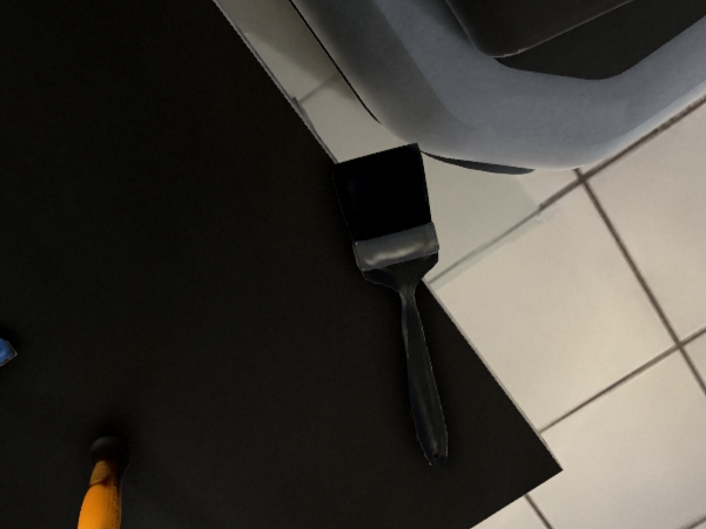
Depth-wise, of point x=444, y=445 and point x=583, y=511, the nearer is point x=444, y=445.
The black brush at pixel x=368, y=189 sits 31.8 cm from the camera.
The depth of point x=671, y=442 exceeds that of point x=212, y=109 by 106.0 cm.
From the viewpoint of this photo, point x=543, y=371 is 128.2 cm away.
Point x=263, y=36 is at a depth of 104.7 cm.
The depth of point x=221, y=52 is 29.7 cm.
